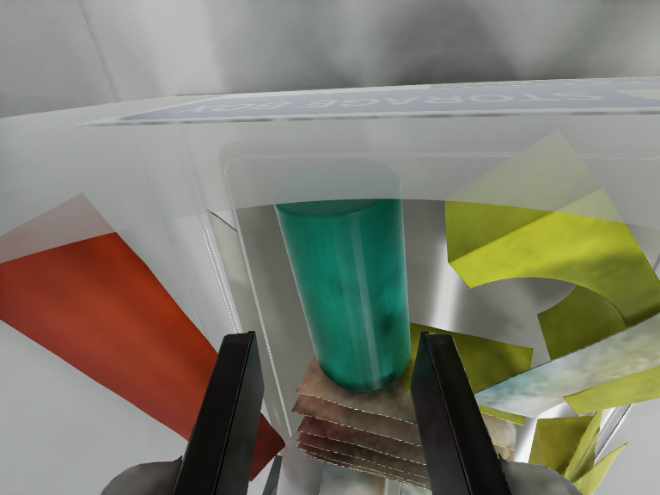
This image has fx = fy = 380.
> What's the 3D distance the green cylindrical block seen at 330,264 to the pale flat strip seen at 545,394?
6.3 cm
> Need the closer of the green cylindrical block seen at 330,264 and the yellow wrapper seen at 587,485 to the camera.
the green cylindrical block
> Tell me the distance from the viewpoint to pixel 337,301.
8.9 cm
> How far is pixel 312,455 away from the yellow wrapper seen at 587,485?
9.9 cm
